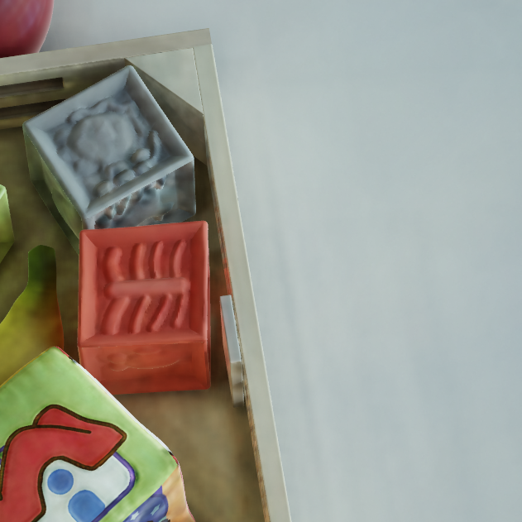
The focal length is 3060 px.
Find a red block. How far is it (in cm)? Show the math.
Pixel: (162, 317)
Edge pixels: (142, 225), (144, 392)
Apparent span = √((144 - 142)² + (392 - 225)²) = 167 px
Physical span ≈ 7.4 cm
Distance = focal length · physical span / apparent span = 3060 · 7.4 / 167 = 135.6 cm
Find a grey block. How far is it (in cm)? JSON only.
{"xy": [102, 161], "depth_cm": 129.0}
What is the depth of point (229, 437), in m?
1.287
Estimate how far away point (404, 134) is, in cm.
134.8
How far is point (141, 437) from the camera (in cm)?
120.7
